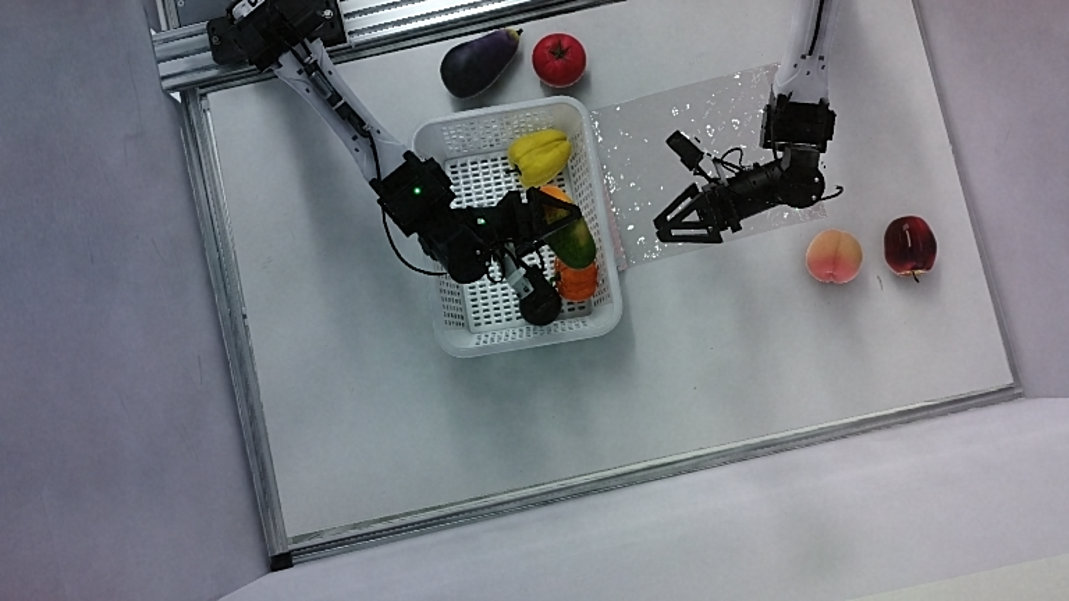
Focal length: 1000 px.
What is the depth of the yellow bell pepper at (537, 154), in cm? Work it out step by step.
Actual size ≈ 9.1 cm
Endpoints: (517, 175), (561, 132)
Size in pixels = sqrt((561 - 517)^2 + (175 - 132)^2) = 62 px
Distance = focal length * actual size / size in pixels = 1000 * 9.1 / 62 = 146.8 cm
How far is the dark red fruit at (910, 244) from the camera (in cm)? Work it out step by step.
Actual size ≈ 8.9 cm
Endpoints: (910, 215), (910, 276)
Size in pixels = 276 - 215 = 61 px
Distance = focal length * actual size / size in pixels = 1000 * 8.9 / 61 = 145.9 cm
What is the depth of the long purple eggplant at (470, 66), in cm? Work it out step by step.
Actual size ≈ 13.3 cm
Endpoints: (442, 81), (519, 43)
Size in pixels = sqrt((519 - 442)^2 + (81 - 43)^2) = 86 px
Distance = focal length * actual size / size in pixels = 1000 * 13.3 / 86 = 154.7 cm
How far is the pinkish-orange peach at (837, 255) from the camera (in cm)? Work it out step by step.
Actual size ≈ 7.8 cm
Endpoints: (806, 255), (862, 255)
Size in pixels = 862 - 806 = 56 px
Distance = focal length * actual size / size in pixels = 1000 * 7.8 / 56 = 139.3 cm
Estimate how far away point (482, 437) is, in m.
1.495
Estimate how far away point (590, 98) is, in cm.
154.7
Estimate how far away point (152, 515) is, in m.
1.149
